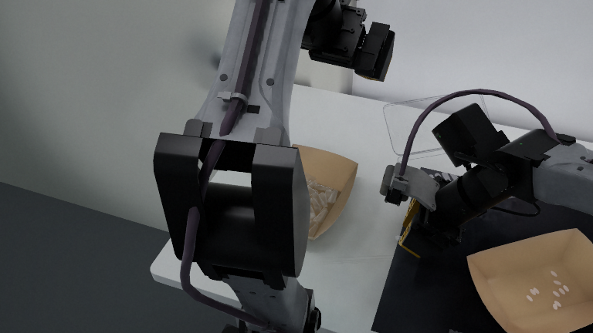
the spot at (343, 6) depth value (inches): 23.6
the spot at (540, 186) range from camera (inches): 24.1
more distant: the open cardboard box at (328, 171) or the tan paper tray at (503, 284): open cardboard box
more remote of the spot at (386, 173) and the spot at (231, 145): spot at (386, 173)
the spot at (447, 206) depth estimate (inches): 29.6
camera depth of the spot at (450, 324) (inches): 30.2
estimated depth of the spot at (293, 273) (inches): 15.6
